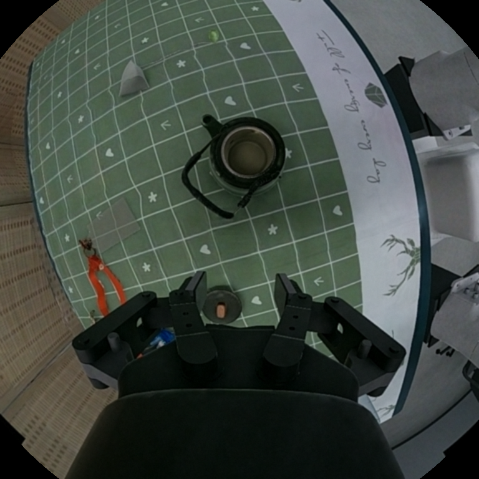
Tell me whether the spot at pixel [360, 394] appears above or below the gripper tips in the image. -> Below.
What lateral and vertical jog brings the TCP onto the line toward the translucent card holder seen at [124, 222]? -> 17.1 centimetres left, 3.4 centimetres up.
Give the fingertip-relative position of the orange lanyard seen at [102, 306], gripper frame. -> 24.2 centimetres left, 10.9 centimetres down, 11.8 centimetres forward.
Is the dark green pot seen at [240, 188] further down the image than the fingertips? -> No.
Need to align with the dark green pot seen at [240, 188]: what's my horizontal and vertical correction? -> 0.1 centimetres left, 7.4 centimetres up.
